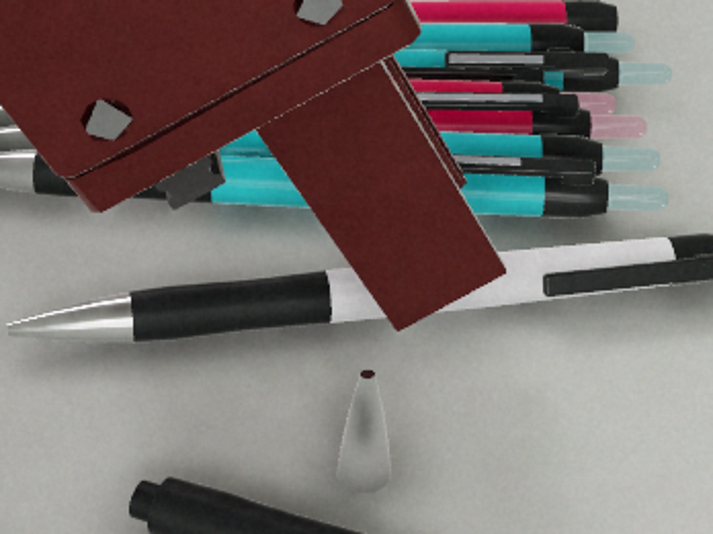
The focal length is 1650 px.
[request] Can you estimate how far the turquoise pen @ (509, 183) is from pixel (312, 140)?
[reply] 7.5 cm
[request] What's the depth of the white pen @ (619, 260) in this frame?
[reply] 30.7 cm
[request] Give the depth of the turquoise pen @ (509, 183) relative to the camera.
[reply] 32.8 cm
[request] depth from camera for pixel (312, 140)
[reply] 26.3 cm
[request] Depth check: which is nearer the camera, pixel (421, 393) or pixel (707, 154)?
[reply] pixel (421, 393)
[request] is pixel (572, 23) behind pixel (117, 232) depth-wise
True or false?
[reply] true
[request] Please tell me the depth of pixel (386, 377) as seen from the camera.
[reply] 29.3 cm
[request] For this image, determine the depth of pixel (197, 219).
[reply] 33.1 cm
